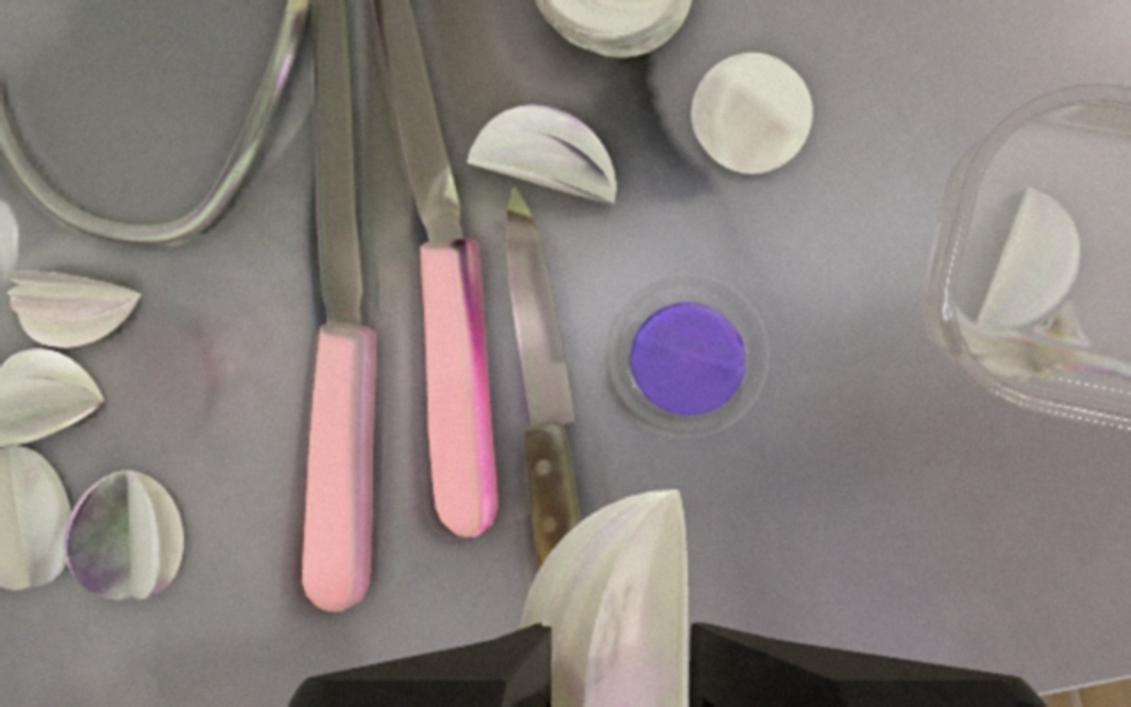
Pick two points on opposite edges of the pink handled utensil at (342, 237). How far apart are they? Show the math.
True size ~ 22.4 cm
Edges: (336, 611), (346, 17)
Size in pixels = sqrt((346 - 336)**2 + (611 - 17)**2) = 594 px
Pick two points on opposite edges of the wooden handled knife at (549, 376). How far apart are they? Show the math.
True size ~ 1.7 cm
Edges: (523, 379), (567, 375)
Size in pixels = sqrt((567 - 523)**2 + (379 - 375)**2) = 44 px
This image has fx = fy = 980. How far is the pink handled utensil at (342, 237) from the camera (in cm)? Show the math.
Depth = focal length * true size / size in pixels = 980 * 22.4 / 594 = 37.0 cm
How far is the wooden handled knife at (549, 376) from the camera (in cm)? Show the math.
Depth = focal length * true size / size in pixels = 980 * 1.7 / 44 = 37.9 cm
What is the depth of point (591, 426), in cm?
37.4
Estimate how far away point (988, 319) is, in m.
0.35
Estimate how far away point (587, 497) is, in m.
0.38
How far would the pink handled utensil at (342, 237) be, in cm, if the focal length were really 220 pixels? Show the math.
Depth = focal length * true size / size in pixels = 220 * 22.4 / 594 = 8.3 cm
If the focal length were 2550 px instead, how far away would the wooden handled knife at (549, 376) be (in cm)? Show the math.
Depth = focal length * true size / size in pixels = 2550 * 1.7 / 44 = 98.5 cm
